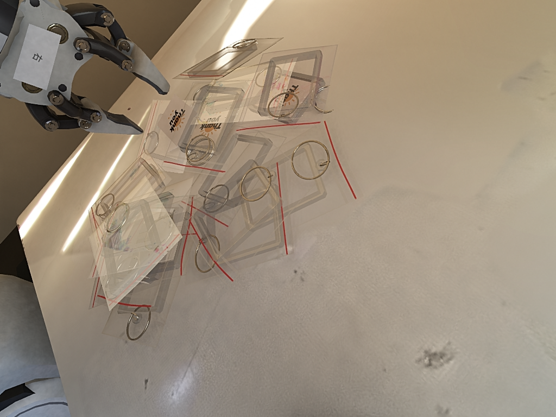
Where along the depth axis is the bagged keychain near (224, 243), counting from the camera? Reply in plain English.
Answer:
Looking through the camera, the bagged keychain near (224, 243) is about 25.3 cm away.
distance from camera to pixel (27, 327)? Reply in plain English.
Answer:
Measured from the camera, pixel (27, 327) is 47.3 cm away.
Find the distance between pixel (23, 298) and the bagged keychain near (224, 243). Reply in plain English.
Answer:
Between pixel (23, 298) and the bagged keychain near (224, 243), the distance is 40.2 cm.
